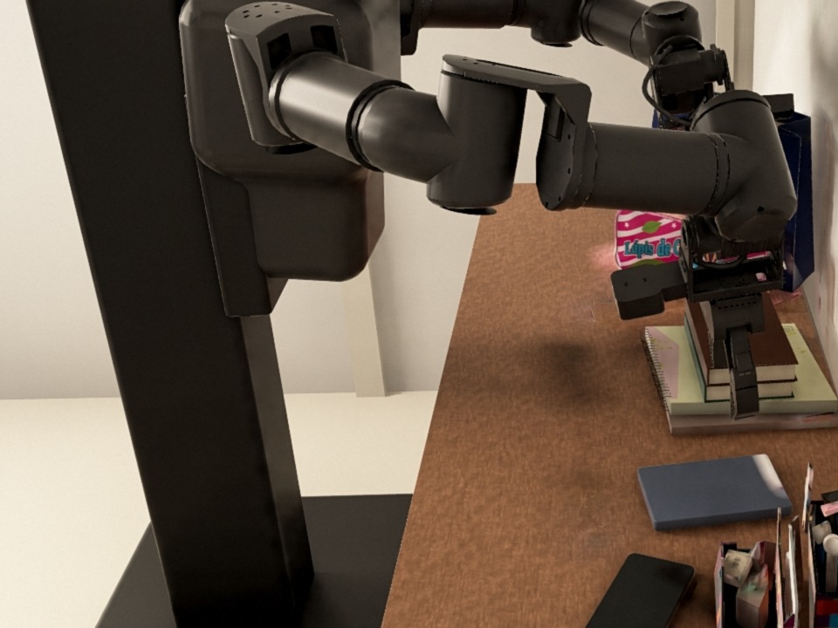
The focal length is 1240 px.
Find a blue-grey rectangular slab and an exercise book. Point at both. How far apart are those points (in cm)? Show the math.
Blue-grey rectangular slab: pixel (717, 487), depth ≈ 135.5 cm
Exercise book: pixel (774, 420), depth ≈ 147.2 cm
Difference in the image plane ≈ 10.4 cm
Depth difference = 147.2 − 135.5 = 11.7 cm
Straight-line distance = √(difference in the image plane² + depth difference²) = √(10.4² + 11.7²) = 15.7 cm
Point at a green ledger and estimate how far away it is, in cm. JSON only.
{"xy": [708, 395], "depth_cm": 147.8}
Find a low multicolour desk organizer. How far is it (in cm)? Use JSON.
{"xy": [776, 600], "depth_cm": 119.9}
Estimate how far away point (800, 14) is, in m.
1.97
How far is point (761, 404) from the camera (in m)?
1.48
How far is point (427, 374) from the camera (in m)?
3.06
